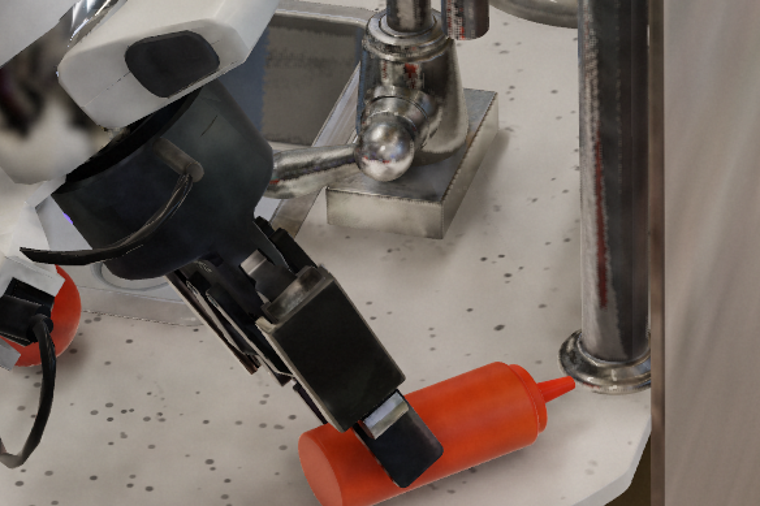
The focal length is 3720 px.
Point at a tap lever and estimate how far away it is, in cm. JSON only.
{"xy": [376, 141], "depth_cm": 151.7}
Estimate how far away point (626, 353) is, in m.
1.454
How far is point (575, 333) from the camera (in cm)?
148.0
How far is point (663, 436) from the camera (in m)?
1.448
